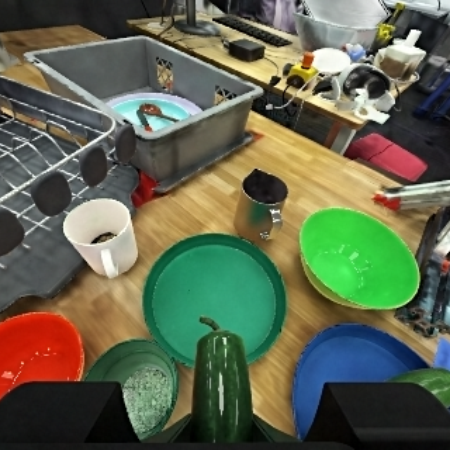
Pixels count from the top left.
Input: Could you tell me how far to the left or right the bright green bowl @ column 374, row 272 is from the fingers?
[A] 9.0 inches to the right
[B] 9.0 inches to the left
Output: A
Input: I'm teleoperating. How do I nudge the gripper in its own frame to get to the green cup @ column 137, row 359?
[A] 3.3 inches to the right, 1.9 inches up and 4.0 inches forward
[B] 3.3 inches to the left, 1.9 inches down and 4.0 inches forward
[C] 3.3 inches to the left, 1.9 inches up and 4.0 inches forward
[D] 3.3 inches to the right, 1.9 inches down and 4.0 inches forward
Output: B
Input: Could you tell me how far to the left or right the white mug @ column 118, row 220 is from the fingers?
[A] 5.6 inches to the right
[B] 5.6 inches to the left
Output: B
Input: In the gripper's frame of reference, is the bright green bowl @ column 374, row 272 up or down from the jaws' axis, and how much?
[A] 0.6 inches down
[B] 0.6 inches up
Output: A
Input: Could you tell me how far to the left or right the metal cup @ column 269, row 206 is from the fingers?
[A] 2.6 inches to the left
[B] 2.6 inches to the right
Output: B
